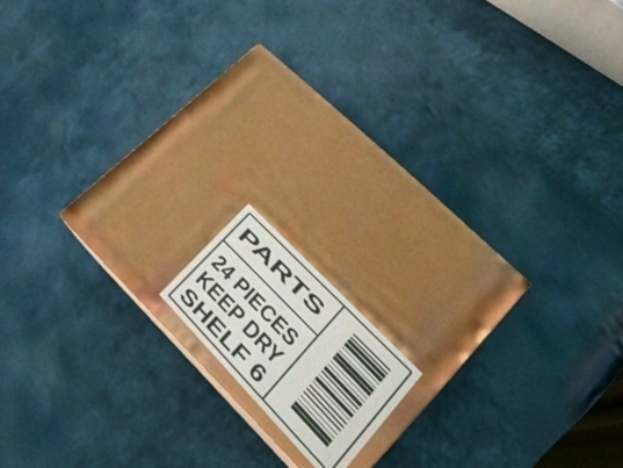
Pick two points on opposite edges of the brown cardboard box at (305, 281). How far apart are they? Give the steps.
Real size ≈ 12.1 cm
Edge pixels: (147, 138), (434, 397)
Size in the image = sqrt((434 - 147)^2 + (397 - 138)^2) = 387 px
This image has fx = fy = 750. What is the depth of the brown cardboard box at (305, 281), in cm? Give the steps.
Depth = focal length * real size / size in the image = 750 * 12.1 / 387 = 23.4 cm
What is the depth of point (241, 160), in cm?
24.5
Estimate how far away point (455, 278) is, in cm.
22.9
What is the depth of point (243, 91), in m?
0.26
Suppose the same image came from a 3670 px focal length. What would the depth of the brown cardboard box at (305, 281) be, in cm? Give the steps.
Depth = focal length * real size / size in the image = 3670 * 12.1 / 387 = 114.7 cm
